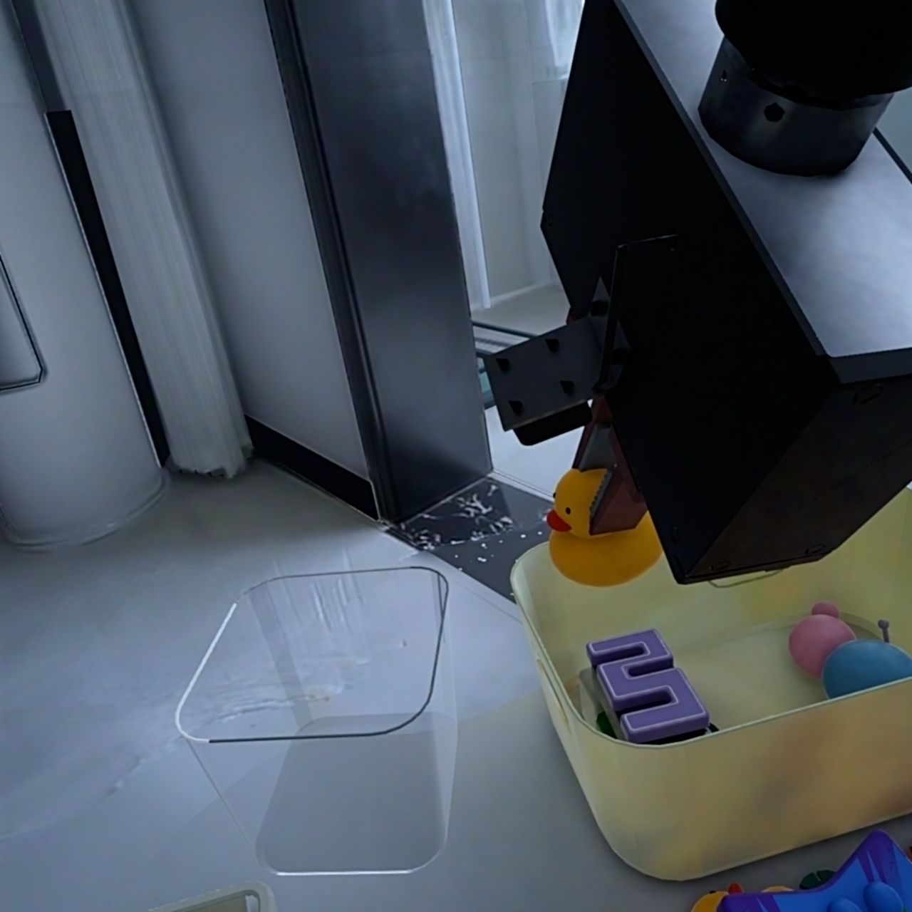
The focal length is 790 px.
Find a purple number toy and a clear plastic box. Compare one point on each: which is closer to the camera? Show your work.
Purple number toy: pixel (620, 675), depth ~ 39.8 cm
Clear plastic box: pixel (301, 754), depth ~ 34.5 cm
Comparison: 34.5 < 39.8
Closer to the camera: clear plastic box
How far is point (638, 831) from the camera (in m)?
0.35
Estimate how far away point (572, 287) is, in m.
0.25
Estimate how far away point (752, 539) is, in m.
0.19
